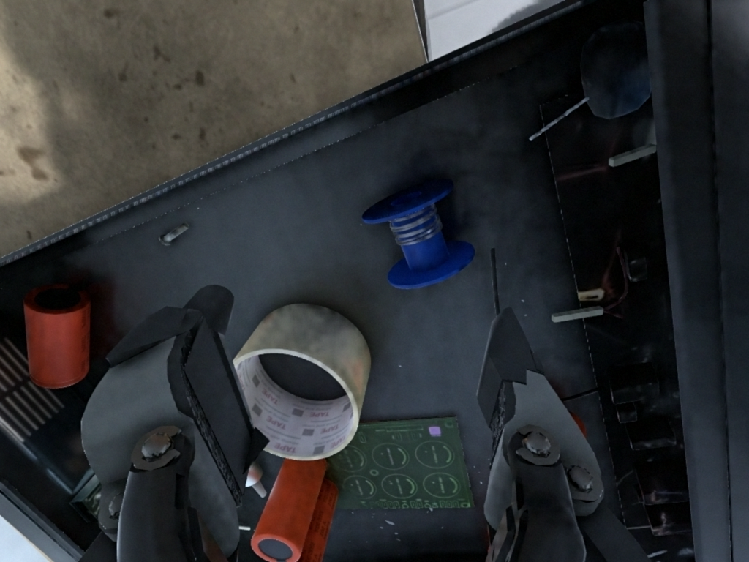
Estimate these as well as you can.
Centering the tool tip on the surface at <663, 377> calls for a sideways translation of 18 cm right.
I need to move sideways to line up with the tape roll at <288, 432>, and the move is 5 cm left.
Along the gripper's pointing direction, the tape roll lies ahead of the fingertips by 6 cm.
To bring the tool in line with the blue spool, nudge it right.
In this image, the surface at <569, 259> sits on the gripper's right.
To reach the surface at <646, 496>, the hand has to go right.
Along the gripper's pointing direction, the surface at <569, 259> lies ahead of the fingertips by 8 cm.
